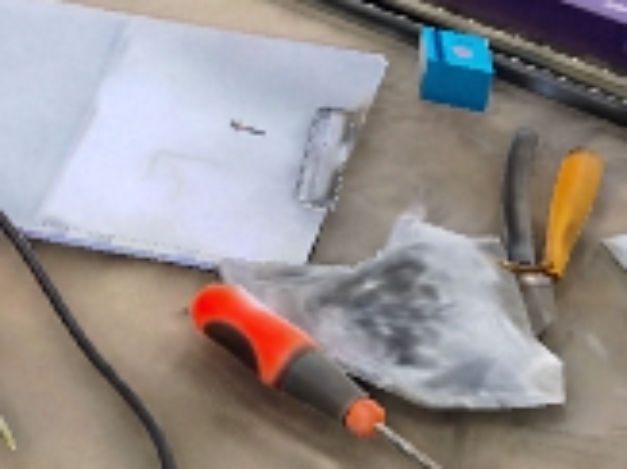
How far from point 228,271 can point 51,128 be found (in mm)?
158

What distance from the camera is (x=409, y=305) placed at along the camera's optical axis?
0.752 meters

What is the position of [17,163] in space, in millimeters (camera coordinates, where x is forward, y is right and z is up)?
(837, -165, 39)

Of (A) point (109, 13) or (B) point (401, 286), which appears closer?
(B) point (401, 286)

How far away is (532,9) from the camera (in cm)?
99.8

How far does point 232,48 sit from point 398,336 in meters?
0.283

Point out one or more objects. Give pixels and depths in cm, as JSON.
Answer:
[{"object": "white clipboard", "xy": [128, 171], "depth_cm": 83.5}]

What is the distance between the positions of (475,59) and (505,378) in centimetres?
27.2

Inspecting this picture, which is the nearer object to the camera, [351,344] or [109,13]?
[351,344]

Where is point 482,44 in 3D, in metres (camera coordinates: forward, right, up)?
(0.938, 0.109, 0.122)

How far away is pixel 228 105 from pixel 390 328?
21.9 cm

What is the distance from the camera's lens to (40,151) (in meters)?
0.846

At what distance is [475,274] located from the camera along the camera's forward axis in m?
0.778

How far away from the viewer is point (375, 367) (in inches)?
28.42

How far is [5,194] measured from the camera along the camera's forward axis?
2.677ft

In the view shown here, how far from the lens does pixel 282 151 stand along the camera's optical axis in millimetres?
861

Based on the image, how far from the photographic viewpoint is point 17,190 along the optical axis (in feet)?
2.687
